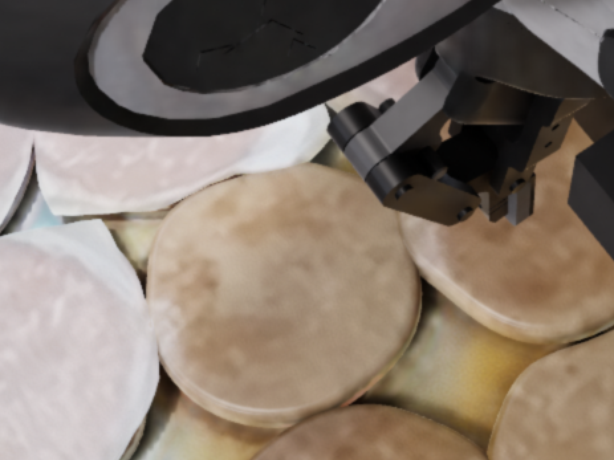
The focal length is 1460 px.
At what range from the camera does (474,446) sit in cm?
47.8

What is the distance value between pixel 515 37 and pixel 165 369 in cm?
24.1

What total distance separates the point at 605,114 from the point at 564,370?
0.096m

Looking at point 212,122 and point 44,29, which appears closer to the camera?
point 44,29

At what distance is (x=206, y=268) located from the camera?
51.6 cm

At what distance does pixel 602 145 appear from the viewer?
0.268 meters

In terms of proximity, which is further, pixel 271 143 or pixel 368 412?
pixel 271 143

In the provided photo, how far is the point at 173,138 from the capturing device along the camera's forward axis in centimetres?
54.3

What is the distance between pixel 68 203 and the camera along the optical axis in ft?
1.770

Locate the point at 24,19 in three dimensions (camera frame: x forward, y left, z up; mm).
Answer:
(159, 30, 23)

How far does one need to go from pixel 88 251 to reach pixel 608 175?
295mm

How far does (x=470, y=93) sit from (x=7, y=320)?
240 millimetres

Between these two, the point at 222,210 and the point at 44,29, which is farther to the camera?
the point at 222,210

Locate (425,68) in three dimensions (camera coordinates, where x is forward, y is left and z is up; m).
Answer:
(0.347, -0.028, 0.038)

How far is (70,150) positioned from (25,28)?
391 millimetres

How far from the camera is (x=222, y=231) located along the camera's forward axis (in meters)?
0.522

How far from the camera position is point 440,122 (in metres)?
0.355

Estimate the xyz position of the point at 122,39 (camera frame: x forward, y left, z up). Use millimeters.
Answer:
(166, 21, 21)

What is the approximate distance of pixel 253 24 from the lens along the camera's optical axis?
0.174 m

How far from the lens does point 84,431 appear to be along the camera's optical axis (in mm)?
497

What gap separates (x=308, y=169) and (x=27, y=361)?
120 mm

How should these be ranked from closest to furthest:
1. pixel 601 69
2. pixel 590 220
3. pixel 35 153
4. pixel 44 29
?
pixel 44 29
pixel 601 69
pixel 590 220
pixel 35 153

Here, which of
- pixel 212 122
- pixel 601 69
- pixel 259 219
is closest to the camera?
pixel 212 122
